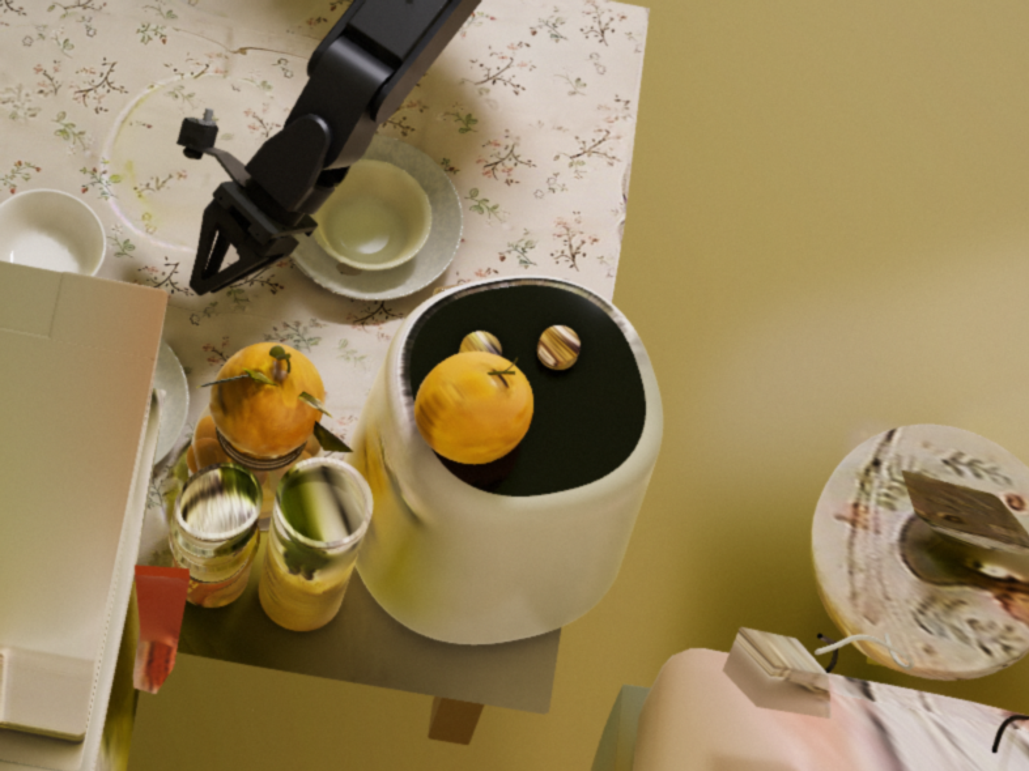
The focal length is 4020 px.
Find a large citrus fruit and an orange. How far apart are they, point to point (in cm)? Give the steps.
Large citrus fruit: at (497, 414), depth ≈ 318.2 cm
Orange: at (243, 407), depth ≈ 333.4 cm
Difference across the image ≈ 21.7 cm
Depth difference = 333.4 − 318.2 = 15.2 cm
Distance = √(difference across the image² + depth difference²) = √(21.7² + 15.2²) = 26.5 cm
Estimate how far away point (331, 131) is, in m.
3.423
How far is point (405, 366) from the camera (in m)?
3.280
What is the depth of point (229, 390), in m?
3.342
